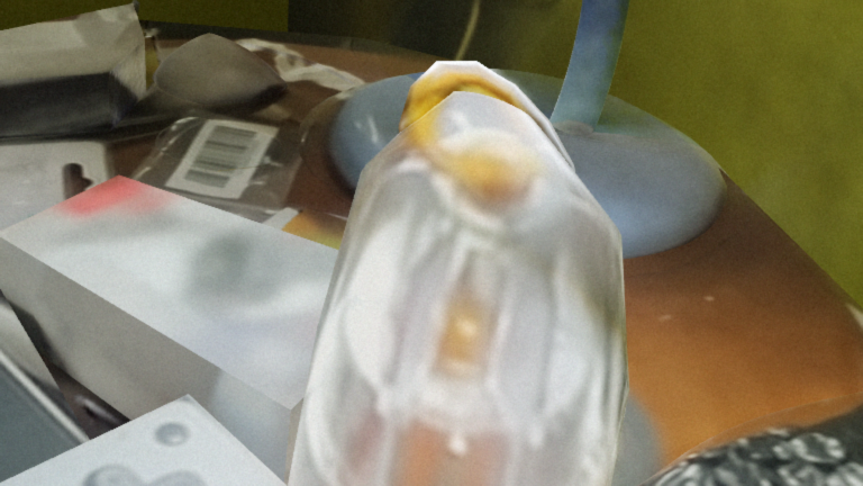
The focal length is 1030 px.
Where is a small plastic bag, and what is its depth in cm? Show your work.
Pixel: (246, 145)
Opposite edges: (158, 134), (275, 160)
Span in the image = √((275 − 158)² + (160 − 134)²) = 120 px
Actual span ≈ 4.3 cm
Depth = focal length × actual span / span in the image = 1030 × 4.3 / 120 = 36.9 cm
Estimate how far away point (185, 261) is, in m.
0.246
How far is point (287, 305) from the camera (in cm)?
23.3
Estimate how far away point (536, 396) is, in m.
0.131
